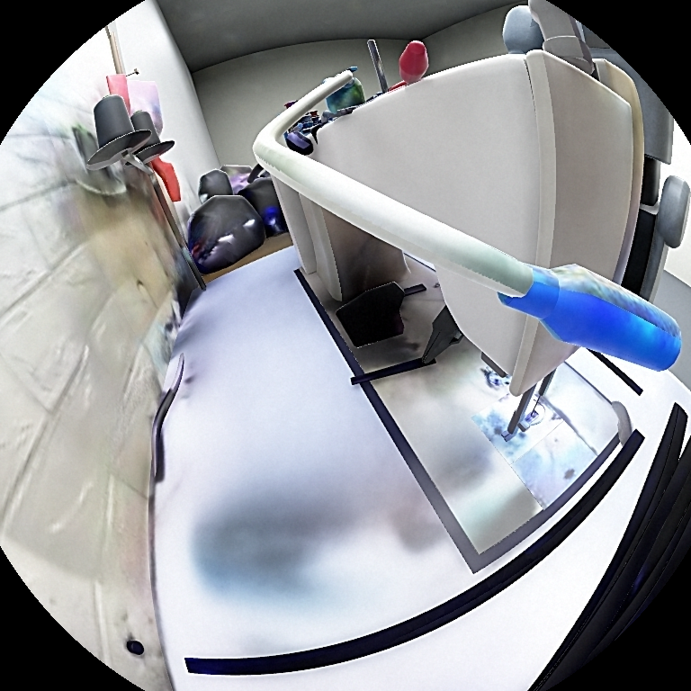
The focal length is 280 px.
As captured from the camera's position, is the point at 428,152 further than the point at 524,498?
No

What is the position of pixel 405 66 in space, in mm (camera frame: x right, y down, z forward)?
(21, -100, 60)

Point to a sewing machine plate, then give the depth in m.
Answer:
(560, 453), 0.153 m

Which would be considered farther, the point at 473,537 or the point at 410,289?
the point at 410,289

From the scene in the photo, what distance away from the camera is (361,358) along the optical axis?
0.287 metres

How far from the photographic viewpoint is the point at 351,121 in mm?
133

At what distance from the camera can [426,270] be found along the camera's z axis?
39.9cm

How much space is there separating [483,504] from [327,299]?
32.6 centimetres

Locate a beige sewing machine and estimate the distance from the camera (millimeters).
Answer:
[535, 174], 56 millimeters

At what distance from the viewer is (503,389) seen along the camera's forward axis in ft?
0.700

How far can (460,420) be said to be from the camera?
0.204 m

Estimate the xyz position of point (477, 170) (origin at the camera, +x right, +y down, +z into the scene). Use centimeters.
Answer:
(4.6, -6.1, 7.5)

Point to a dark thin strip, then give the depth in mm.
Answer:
(365,377), 260 mm

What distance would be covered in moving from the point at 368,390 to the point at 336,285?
0.597ft

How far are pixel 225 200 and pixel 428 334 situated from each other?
68.3 centimetres

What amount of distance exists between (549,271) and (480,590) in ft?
0.572

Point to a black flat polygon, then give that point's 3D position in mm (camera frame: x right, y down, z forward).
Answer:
(372, 326), at (32, -22, 315)

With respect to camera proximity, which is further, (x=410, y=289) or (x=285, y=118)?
(x=410, y=289)

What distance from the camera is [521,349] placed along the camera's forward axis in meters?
0.096

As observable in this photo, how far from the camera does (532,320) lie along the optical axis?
0.084 metres

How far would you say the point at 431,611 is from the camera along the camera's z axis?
10.2 centimetres

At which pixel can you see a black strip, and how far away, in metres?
(597, 493), 0.115 metres
